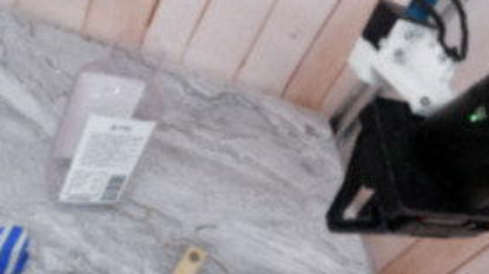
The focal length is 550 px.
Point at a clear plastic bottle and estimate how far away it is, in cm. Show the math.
Position in the image: (101, 100)
Endpoints: (65, 104), (154, 135)
Apparent size = √((154 − 65)² + (135 − 104)²) = 94 px
Physical size ≈ 6.5 cm
Distance = focal length × physical size / apparent size = 550 × 6.5 / 94 = 38.0 cm
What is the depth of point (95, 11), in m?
0.60
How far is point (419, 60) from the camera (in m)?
0.32
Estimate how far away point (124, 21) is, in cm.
60.8
